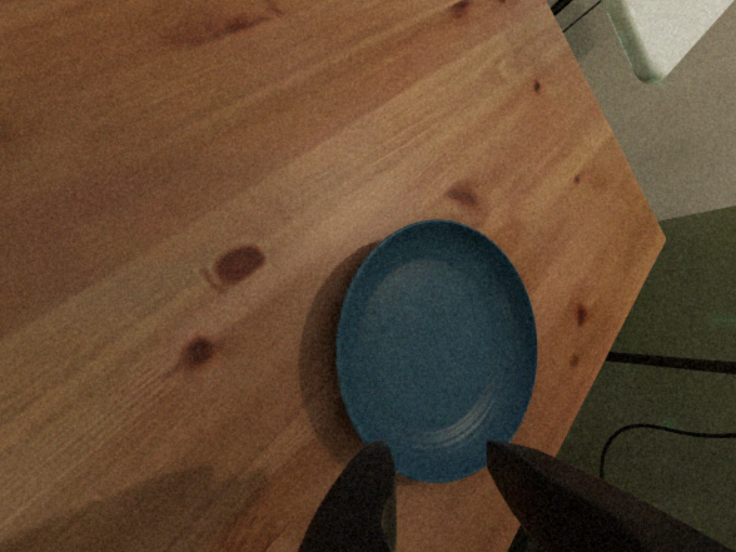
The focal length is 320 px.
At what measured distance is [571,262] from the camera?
380 millimetres

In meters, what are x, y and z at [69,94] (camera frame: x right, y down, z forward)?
(-0.168, -0.102, 0.176)

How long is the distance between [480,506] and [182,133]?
1.209 feet

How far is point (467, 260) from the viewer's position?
0.292 m

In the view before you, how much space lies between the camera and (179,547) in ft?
0.588

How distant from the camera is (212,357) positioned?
0.196 metres

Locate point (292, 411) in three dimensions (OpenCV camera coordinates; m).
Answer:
(-0.051, 0.091, 0.216)

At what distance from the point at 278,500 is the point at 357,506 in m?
0.164

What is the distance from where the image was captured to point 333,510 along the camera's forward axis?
3.05 inches

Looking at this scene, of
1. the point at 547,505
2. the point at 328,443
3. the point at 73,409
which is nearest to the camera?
the point at 547,505

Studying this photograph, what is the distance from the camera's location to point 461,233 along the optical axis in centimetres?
27.4

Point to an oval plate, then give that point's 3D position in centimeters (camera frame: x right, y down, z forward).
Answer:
(416,324), at (3.9, 4.0, 26.4)

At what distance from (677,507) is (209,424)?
995mm

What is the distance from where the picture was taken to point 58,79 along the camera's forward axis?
174 mm

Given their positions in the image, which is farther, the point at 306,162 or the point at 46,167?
the point at 306,162

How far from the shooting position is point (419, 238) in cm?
26.4

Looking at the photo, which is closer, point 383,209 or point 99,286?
point 99,286

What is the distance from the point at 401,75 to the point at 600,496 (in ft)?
1.031
